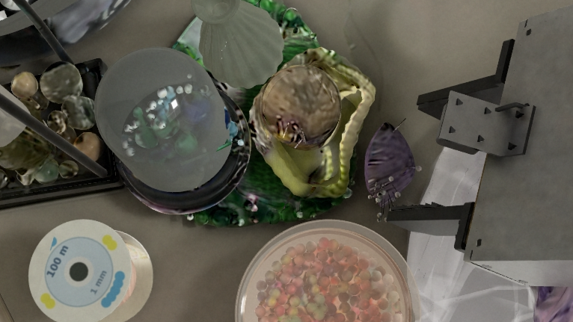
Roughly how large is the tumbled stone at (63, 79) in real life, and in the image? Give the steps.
Real span ≈ 2.8 cm
Edge pixels: (41, 90), (79, 73)
Span in the image = √((79 − 41)² + (90 − 73)²) = 42 px
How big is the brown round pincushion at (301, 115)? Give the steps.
Real span ≈ 5.6 cm
Edge pixels: (301, 65), (301, 150)
Span in the image = 150 − 65 = 85 px
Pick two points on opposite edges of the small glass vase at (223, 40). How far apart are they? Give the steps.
Real span ≈ 5.0 cm
Edge pixels: (202, 60), (259, 8)
Span in the image = √((259 − 202)² + (60 − 8)²) = 77 px
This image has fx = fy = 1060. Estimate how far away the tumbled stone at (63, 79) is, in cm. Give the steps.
Depth = focal length × real span ÷ span in the image = 1060 × 2.8 ÷ 42 = 70.7 cm
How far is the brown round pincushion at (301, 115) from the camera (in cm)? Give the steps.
Depth = focal length × real span ÷ span in the image = 1060 × 5.6 ÷ 85 = 69.8 cm
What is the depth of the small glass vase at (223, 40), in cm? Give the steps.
Depth = focal length × real span ÷ span in the image = 1060 × 5.0 ÷ 77 = 68.8 cm
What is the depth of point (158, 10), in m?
0.750
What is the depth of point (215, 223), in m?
0.702
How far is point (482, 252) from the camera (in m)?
0.548
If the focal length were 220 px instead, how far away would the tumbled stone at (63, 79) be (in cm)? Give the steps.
Depth = focal length × real span ÷ span in the image = 220 × 2.8 ÷ 42 = 14.7 cm
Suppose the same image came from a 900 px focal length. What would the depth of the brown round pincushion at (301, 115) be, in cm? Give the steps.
Depth = focal length × real span ÷ span in the image = 900 × 5.6 ÷ 85 = 59.3 cm
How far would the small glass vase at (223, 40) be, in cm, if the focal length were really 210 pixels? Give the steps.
Depth = focal length × real span ÷ span in the image = 210 × 5.0 ÷ 77 = 13.6 cm
